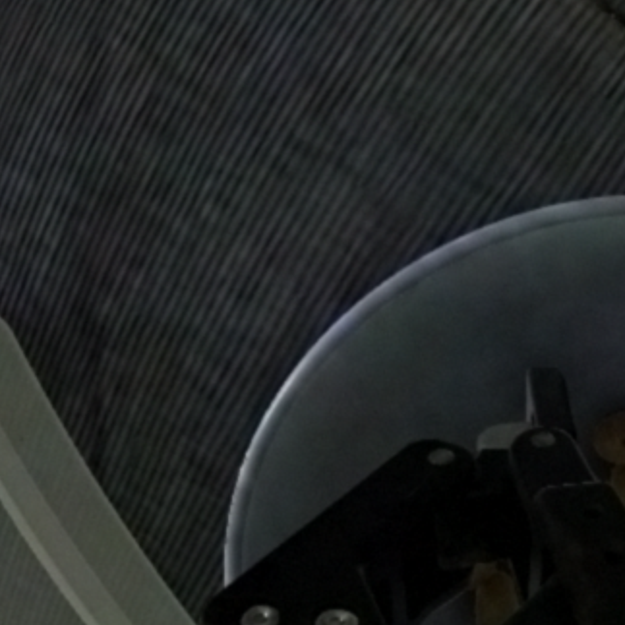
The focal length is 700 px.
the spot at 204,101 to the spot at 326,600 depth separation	3.8 in
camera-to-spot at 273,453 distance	4.9 in
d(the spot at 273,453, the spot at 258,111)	3.7 in
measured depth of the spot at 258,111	7.0 in
